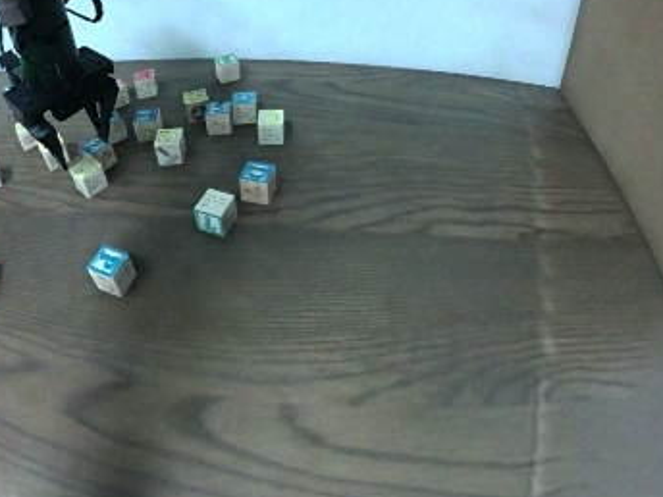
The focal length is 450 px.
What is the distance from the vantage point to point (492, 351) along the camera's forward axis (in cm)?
37.0

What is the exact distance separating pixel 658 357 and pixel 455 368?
0.728 ft

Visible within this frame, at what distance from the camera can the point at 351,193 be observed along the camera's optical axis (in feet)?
1.583

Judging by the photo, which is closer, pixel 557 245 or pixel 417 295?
pixel 417 295

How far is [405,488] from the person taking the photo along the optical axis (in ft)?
0.969

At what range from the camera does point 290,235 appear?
0.440 metres

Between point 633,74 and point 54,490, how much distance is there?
737 mm

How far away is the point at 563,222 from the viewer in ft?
1.551

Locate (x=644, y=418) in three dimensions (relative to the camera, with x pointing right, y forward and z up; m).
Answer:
(0.282, 0.324, -0.158)

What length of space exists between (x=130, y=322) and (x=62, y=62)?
23.7cm

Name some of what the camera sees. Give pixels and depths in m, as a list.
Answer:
- letter block (261,189): 0.449 m

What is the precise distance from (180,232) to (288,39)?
1.240 ft

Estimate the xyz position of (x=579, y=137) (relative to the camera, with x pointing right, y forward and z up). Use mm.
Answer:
(366, 586, 157)

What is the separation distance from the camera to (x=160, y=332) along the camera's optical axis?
364mm

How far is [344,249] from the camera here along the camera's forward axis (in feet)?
1.422

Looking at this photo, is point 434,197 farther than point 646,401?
Yes

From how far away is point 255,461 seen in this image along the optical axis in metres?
0.303

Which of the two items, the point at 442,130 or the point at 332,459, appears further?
the point at 442,130
